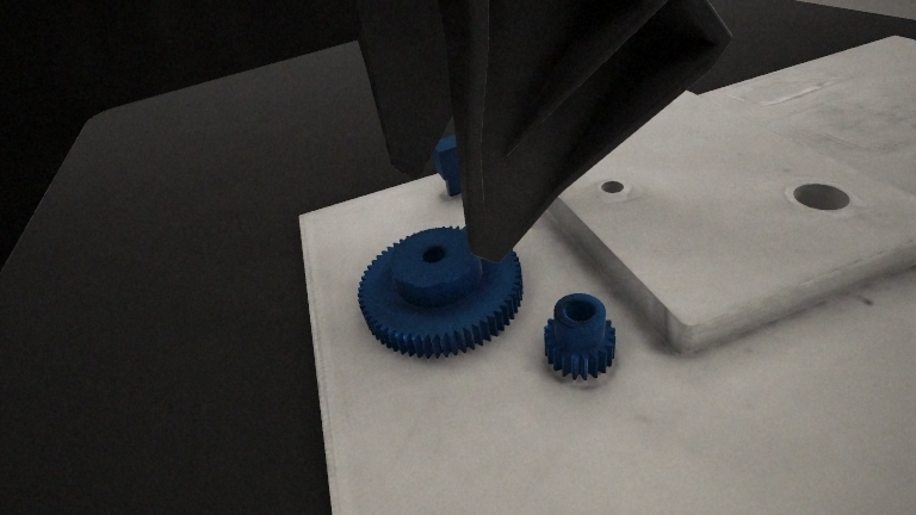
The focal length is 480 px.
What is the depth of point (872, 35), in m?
0.33
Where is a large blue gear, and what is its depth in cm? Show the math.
Pixel: (439, 306)
Endpoints: (359, 303), (522, 281)
Size in pixels = √((522 - 359)² + (303 - 281)²) = 164 px
Actual size ≈ 6.0 cm
Depth = focal length · actual size / size in pixels = 480 · 6.0 / 164 = 17.6 cm
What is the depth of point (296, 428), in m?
0.16
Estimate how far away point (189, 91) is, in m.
0.47
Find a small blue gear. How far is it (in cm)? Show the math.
Pixel: (588, 337)
Endpoints: (579, 293), (579, 374)
Size in pixels = 374 - 293 = 81 px
Actual size ≈ 2.5 cm
Depth = focal length · actual size / size in pixels = 480 · 2.5 / 81 = 14.8 cm
